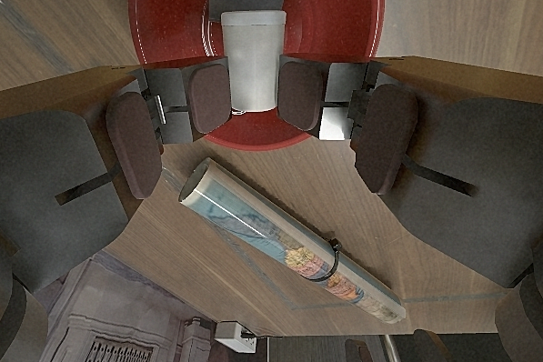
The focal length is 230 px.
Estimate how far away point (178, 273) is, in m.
0.509
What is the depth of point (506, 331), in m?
0.039
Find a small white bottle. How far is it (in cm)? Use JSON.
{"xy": [248, 89], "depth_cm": 12.5}
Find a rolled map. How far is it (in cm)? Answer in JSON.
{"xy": [280, 239], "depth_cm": 28.4}
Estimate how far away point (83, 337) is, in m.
0.400
